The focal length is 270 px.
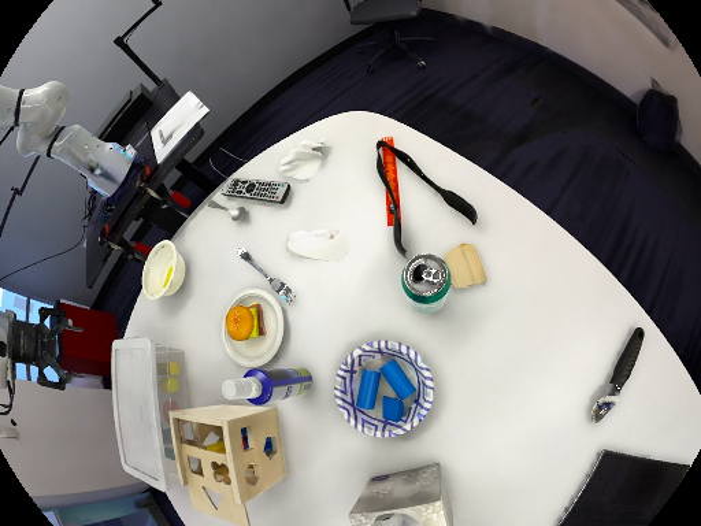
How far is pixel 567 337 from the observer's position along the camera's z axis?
33.7cm

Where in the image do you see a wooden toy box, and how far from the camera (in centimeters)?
[236, 507], 27.1 centimeters

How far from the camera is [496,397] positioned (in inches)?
13.65

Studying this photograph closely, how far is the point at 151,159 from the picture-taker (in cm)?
59.0

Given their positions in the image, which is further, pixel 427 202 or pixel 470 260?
pixel 427 202

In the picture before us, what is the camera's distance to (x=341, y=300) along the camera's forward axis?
471mm

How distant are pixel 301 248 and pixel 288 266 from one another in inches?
1.73

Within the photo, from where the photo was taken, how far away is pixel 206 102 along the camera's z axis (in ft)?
5.296

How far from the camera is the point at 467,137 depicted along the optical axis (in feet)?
4.435

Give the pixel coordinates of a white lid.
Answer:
(141, 406)

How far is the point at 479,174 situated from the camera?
18.47 inches

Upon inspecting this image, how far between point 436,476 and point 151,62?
7.597 feet

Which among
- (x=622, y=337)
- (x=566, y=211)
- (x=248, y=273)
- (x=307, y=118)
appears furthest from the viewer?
(x=307, y=118)

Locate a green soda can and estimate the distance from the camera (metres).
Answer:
(433, 291), 0.316 metres

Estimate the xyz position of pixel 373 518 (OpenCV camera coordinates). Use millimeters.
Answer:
(28, 312, 230)

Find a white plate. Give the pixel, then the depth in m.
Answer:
[274,323], 0.490 m

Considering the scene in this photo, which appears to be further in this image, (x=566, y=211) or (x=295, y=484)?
(x=566, y=211)

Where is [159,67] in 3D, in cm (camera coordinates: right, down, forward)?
(-128.2, -130.9, 117.9)

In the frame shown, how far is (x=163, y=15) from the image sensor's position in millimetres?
919

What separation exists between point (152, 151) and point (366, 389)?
2.709 ft

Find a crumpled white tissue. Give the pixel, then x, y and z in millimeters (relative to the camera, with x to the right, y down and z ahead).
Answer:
[292, 162], at (-136, -234, 598)

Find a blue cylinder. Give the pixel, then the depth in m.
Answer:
(366,403), 0.373 m

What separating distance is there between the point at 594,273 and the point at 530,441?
0.307 m
